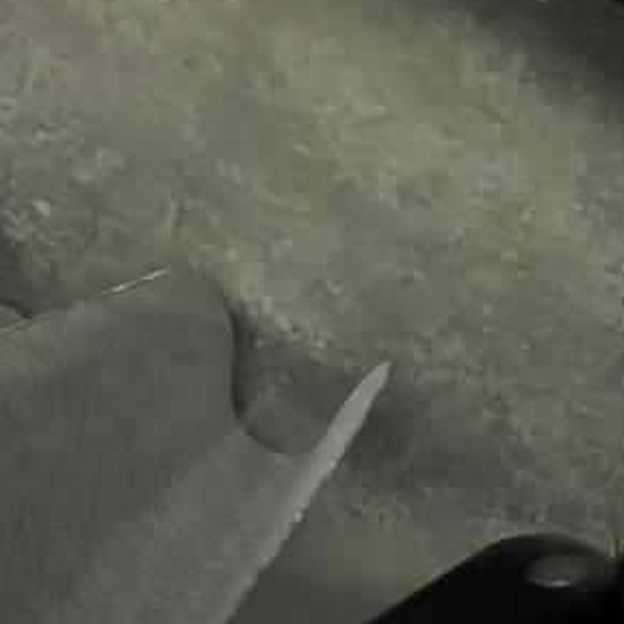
Prompt: What's the camera depth reading for pixel (317, 354), in meters?
Response: 1.086

Prompt: What's the camera's distance to pixel (317, 406), in meters?
Response: 1.090

Prompt: Can you tell how far pixel (371, 456) is from the camera, in meters?
Response: 1.090

Prompt: How far away does pixel (549, 293) sit from the point where this was shot, in meters?
Response: 1.063

Prompt: Give me the depth of pixel (293, 412). In meters, please.
Response: 1.093

Prompt: please estimate depth for pixel (432, 204)
In meters, please.
Response: 1.064

Prompt: For this image, determine the depth of pixel (462, 191). In meters, please.
Response: 1.060

